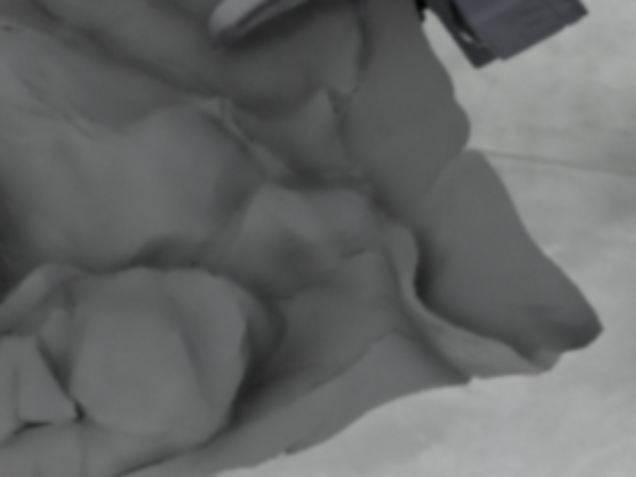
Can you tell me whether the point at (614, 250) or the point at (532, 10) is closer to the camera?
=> The point at (532, 10)
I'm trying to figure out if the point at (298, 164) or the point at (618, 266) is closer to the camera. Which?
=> The point at (298, 164)
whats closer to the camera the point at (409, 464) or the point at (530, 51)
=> The point at (409, 464)
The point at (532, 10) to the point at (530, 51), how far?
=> Approximately 42.5 cm
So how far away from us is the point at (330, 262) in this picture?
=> Approximately 61.4 cm
